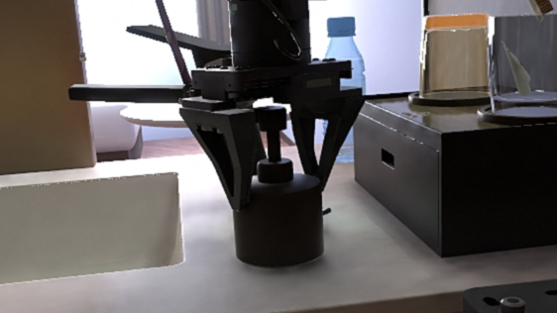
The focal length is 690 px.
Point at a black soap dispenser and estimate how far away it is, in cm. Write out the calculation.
Location: (290, 229)
Edge pixels: (234, 223), (322, 219)
Apparent size = √((322 − 234)² + (223 − 219)²) = 88 px
Actual size ≈ 6.6 cm
Depth = focal length × actual size / apparent size = 690 × 6.6 / 88 = 51.8 cm
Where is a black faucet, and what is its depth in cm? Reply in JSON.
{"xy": [105, 93], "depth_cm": 63.2}
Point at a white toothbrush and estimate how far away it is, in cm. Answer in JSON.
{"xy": [539, 2], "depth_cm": 53.8}
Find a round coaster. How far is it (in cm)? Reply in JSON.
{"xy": [414, 99], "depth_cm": 67.7}
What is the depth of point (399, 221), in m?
0.605
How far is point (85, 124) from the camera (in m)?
0.901
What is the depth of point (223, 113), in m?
0.447
